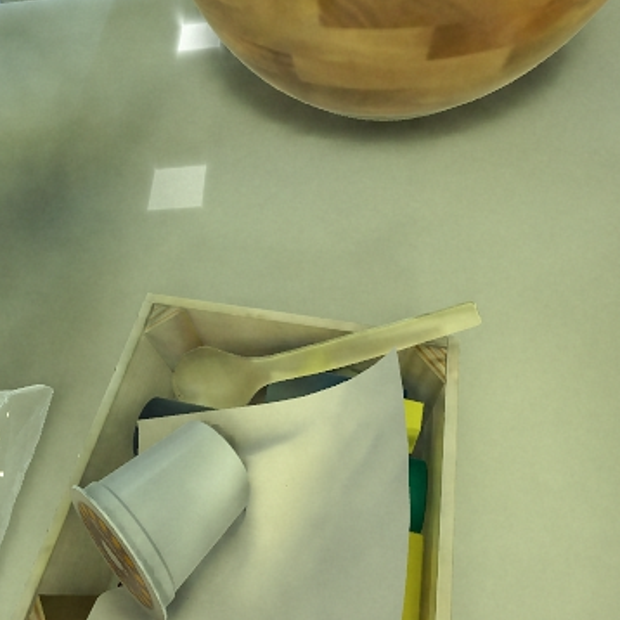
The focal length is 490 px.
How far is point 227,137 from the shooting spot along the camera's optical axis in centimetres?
34.8

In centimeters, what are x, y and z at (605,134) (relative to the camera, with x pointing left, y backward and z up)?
(-19.2, -32.5, 11.5)

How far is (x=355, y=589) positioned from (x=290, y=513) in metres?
0.04

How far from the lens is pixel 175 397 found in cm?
25.2

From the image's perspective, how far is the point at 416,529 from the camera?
0.20 m

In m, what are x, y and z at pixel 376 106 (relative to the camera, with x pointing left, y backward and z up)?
(-0.039, -0.285, 0.120)

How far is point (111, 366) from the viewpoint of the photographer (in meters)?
0.27

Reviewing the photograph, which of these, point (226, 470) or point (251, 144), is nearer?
point (226, 470)

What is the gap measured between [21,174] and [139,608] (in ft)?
1.01

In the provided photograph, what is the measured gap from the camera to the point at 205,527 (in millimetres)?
162

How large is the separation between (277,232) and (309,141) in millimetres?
83

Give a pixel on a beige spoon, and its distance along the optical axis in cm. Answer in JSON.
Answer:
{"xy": [231, 378], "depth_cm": 24.1}

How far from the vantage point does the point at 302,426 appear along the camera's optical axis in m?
0.18

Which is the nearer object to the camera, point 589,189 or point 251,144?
point 589,189

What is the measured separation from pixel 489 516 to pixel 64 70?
0.46 metres

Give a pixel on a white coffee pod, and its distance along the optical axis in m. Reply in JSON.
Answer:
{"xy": [168, 504], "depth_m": 0.155}

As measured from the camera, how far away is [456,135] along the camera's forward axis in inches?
13.12

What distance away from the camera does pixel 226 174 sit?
330 mm

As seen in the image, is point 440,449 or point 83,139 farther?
point 83,139
